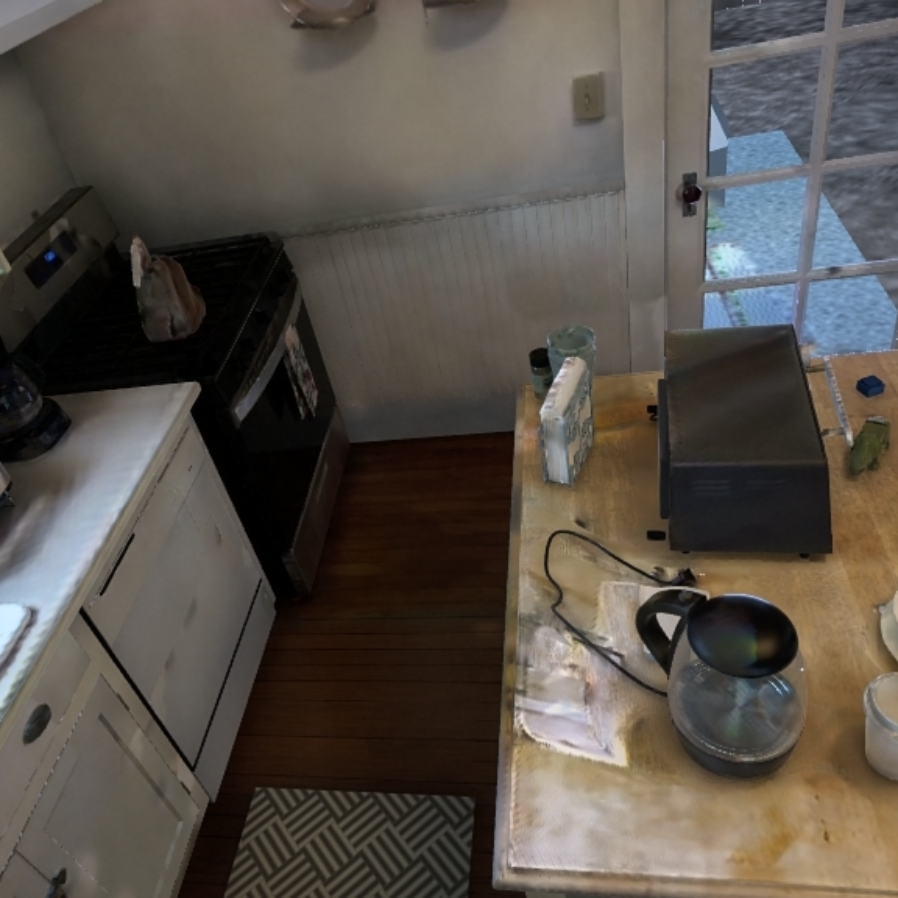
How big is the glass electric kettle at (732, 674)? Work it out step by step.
Real size ≈ 22.8 cm
Edges: (703, 594), (769, 773)
Apparent size = sqrt((769 - 703)^2 + (773 - 594)^2) = 191 px
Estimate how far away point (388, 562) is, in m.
2.658
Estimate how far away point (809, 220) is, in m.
2.380
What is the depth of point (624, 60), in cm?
215.8
